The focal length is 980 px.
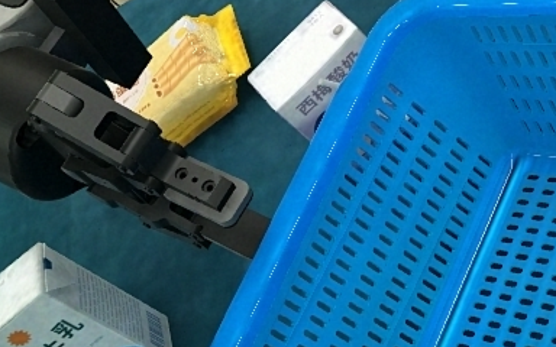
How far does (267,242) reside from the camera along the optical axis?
45.8 centimetres

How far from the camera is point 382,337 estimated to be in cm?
48.1

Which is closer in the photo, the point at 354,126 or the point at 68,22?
the point at 354,126

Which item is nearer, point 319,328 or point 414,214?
point 319,328

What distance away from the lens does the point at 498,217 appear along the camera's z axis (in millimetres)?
509

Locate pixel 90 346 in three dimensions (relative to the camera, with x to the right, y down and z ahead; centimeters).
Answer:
(-11.0, 10.1, 58.2)

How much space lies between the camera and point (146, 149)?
0.446 metres

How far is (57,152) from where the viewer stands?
1.679 feet

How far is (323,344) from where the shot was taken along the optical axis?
0.462 meters

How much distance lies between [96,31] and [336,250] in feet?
0.623

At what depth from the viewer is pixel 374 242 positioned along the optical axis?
1.573 ft

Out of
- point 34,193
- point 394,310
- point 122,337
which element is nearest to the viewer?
point 394,310

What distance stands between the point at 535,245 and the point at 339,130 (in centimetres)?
11.6

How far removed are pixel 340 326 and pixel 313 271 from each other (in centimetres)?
3.2

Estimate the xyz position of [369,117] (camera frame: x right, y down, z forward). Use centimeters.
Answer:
(4.5, -2.7, 47.5)

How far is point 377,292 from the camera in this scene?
480 mm

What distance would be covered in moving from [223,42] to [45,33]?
0.194 meters

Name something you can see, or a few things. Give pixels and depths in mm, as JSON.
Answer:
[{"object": "blue basket", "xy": [427, 73], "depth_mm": 493}]
